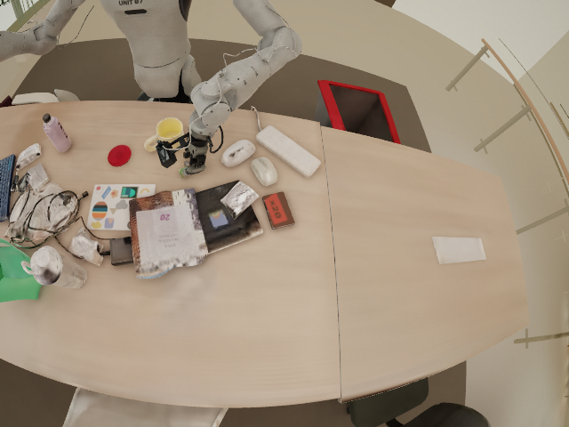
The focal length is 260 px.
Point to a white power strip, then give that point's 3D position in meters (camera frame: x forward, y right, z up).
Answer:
[285,144], at (0.916, 0.005, 0.245)

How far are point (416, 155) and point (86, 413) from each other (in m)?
1.625

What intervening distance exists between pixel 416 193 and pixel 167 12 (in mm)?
1138

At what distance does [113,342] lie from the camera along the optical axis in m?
0.567

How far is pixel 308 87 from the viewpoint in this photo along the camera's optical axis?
2.219 m

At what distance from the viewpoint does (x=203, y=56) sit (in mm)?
2070

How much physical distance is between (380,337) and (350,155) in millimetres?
693

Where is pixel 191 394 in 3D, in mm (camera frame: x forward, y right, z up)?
(575, -255, -496)

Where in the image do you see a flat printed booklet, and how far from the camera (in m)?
[158,245], 0.670 m

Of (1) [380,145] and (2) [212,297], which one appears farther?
(1) [380,145]

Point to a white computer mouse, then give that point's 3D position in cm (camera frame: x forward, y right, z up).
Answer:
(236, 157), at (84.5, -15.9, 18.3)

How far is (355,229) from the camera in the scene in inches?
35.22

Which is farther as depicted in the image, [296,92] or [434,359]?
[296,92]

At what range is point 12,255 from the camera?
420mm

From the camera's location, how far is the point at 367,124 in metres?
1.787

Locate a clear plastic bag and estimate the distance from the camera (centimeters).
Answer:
(21,230), 55.0 centimeters

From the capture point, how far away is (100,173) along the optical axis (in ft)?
2.397

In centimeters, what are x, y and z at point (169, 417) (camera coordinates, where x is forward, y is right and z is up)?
(56.5, -34.1, -60.4)

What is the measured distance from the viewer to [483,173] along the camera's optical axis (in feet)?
4.239

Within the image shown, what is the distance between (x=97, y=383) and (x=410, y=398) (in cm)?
131.4

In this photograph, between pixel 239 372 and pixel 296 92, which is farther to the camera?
pixel 296 92
